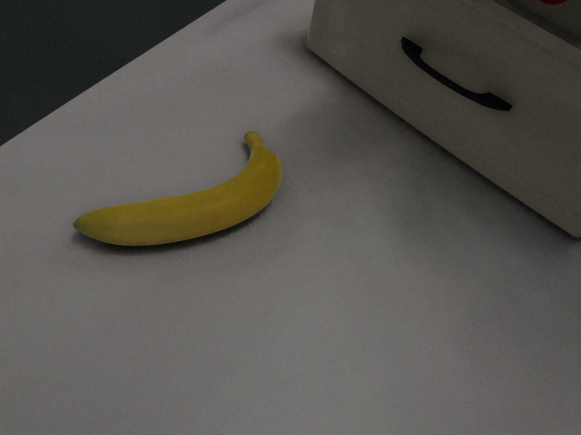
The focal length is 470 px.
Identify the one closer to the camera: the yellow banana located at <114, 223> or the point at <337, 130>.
That's the yellow banana located at <114, 223>.
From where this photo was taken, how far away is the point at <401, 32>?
Roughly 0.501 m.
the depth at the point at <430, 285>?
Maybe 0.432 m.
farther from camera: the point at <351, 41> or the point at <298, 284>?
Farther: the point at <351, 41>
